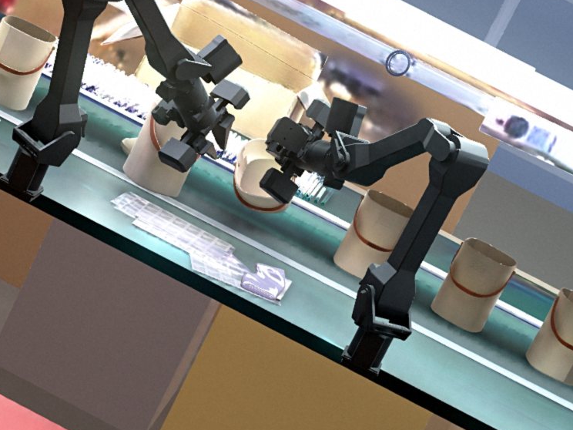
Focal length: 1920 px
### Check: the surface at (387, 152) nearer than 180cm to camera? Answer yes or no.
no

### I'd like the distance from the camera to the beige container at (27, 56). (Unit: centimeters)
349cm

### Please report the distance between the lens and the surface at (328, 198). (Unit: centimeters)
398cm

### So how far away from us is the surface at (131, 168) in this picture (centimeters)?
346cm

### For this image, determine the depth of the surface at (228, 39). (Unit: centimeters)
443cm

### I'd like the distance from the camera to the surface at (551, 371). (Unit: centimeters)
353cm

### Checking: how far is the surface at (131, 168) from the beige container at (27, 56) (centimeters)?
28cm

